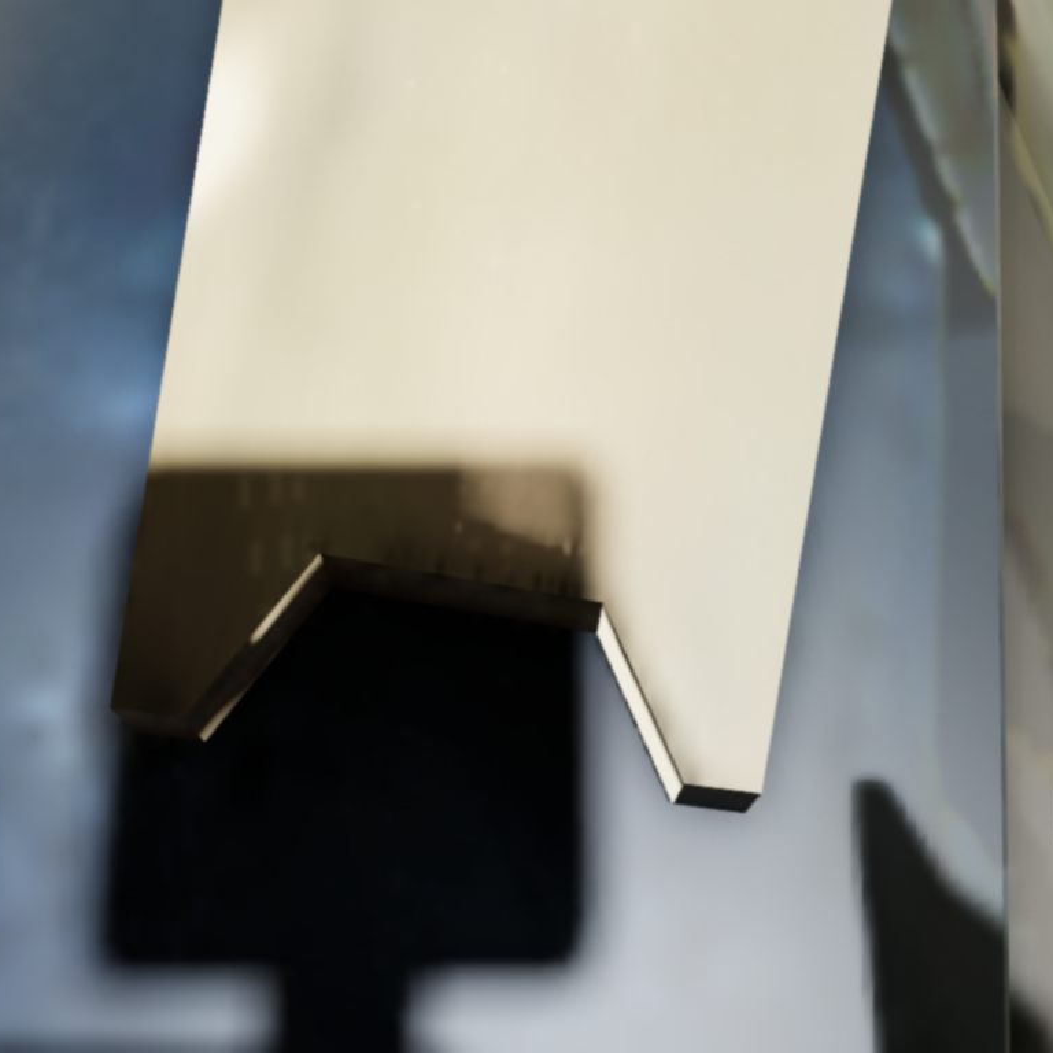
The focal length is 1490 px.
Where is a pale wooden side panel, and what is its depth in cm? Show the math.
Location: (555, 359)
Edge pixels: (172, 312), (823, 416)
Size in pixels = √((823 − 172)² + (416 − 312)²) = 659 px
True size ≈ 6.3 cm
Depth = focal length × true size / size in pixels = 1490 × 6.3 / 659 = 14.2 cm
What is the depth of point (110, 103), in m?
0.165
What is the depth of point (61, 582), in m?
0.145
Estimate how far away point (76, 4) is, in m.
0.169
